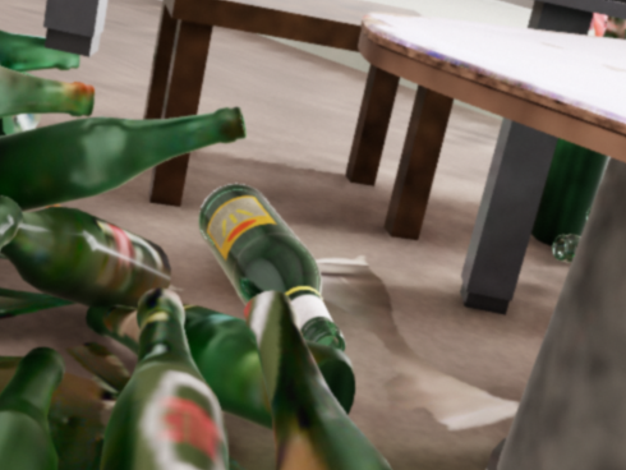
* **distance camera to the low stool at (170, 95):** 1.077 metres.
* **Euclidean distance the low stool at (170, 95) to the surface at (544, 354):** 0.535 metres.
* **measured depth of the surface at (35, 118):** 0.987 metres.
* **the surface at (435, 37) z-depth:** 0.547 metres.
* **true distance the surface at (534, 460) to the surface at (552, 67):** 0.235 metres.
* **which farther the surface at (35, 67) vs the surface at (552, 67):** The surface at (35, 67).
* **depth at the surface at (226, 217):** 0.944 metres.
